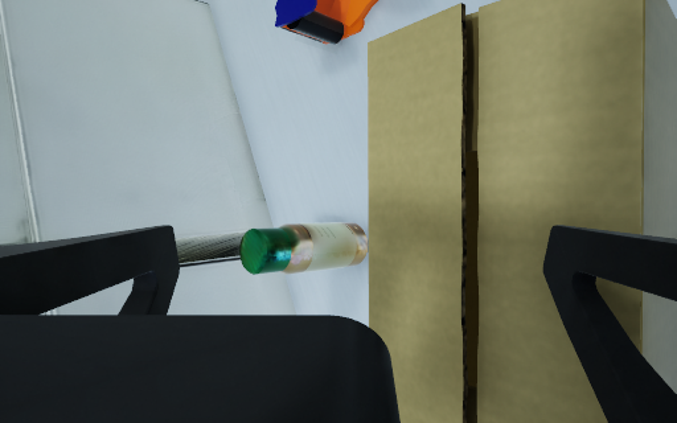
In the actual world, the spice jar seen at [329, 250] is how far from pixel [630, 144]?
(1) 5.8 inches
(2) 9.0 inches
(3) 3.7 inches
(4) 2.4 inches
(2)

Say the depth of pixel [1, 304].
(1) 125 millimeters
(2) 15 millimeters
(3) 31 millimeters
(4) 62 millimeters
(4)

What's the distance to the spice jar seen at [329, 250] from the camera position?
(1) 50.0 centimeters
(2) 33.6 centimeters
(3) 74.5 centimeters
(2)

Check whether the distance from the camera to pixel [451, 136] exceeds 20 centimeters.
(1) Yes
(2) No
(2)

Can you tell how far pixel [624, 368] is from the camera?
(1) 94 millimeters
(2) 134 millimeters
(1)

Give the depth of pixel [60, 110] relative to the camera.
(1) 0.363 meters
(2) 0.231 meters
(1)

